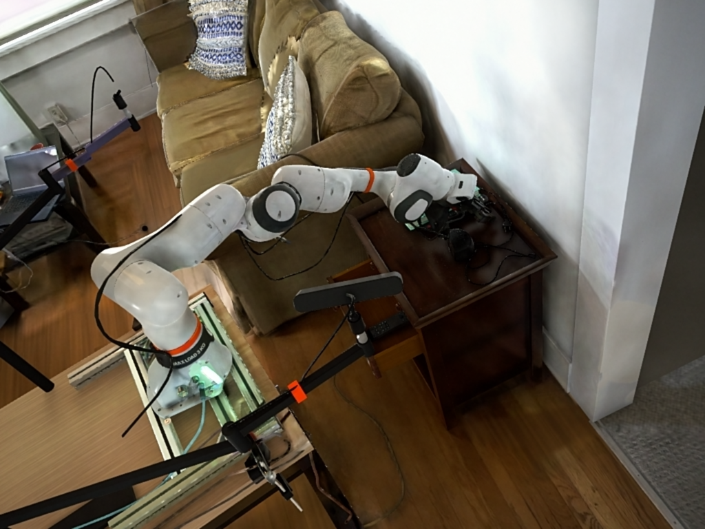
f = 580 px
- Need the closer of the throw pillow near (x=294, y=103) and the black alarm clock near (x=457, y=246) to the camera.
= black alarm clock
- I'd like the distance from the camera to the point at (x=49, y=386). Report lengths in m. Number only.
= 1.6
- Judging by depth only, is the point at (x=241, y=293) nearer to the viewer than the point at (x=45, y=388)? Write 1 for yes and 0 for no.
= 0
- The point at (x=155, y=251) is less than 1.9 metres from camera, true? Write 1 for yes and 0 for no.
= 1
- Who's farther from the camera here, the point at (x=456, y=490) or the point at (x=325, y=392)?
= point at (x=325, y=392)
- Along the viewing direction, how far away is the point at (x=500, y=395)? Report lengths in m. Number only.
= 2.0
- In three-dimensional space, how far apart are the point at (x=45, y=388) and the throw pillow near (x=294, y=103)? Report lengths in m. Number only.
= 1.2
